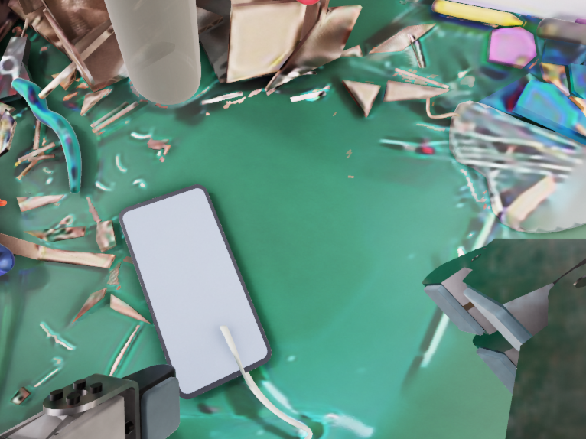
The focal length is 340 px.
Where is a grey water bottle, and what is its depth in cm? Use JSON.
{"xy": [156, 39], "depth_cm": 24.5}
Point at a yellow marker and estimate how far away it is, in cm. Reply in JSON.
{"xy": [448, 10], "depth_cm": 38.2}
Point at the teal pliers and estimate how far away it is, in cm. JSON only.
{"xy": [13, 89], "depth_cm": 28.7}
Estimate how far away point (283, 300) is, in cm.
27.9
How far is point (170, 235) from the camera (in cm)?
27.3
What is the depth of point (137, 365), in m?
0.25
